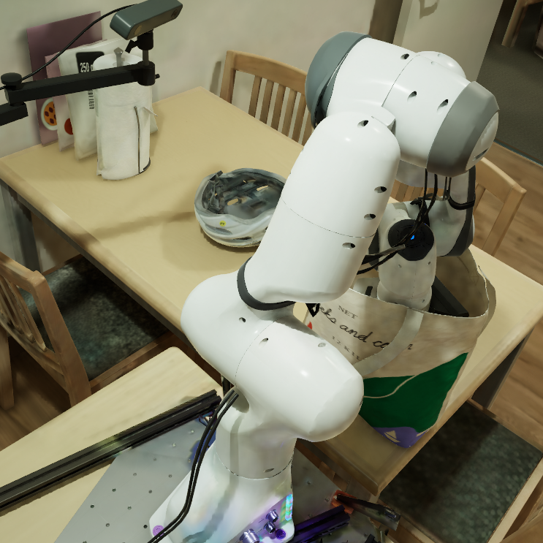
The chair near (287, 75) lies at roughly 216.3 cm from the camera.
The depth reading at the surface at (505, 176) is 180.9 cm.
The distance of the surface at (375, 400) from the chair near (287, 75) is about 130.9 cm.
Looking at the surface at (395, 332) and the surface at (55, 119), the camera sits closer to the surface at (395, 332).
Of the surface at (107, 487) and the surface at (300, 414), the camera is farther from the surface at (107, 487).
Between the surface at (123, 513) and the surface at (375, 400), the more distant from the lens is the surface at (375, 400).
